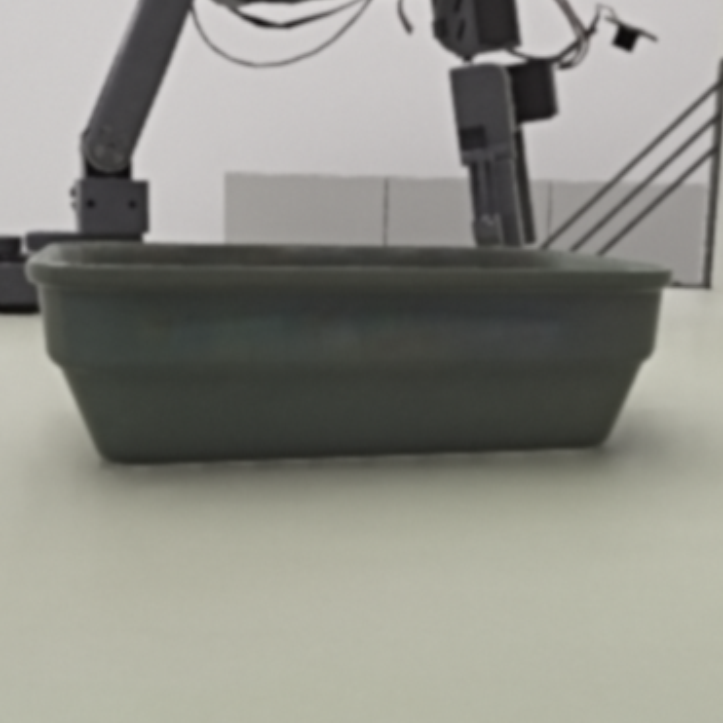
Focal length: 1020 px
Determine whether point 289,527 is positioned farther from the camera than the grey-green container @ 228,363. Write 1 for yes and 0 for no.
0
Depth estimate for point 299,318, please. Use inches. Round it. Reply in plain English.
The camera is separated from point 299,318 by 10 inches.
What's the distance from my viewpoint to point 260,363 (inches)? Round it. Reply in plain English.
Looking through the camera, point 260,363 is about 10 inches away.
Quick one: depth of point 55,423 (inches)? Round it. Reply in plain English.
The estimated depth of point 55,423 from the camera is 12 inches.
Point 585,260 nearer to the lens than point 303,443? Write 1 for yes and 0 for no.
0
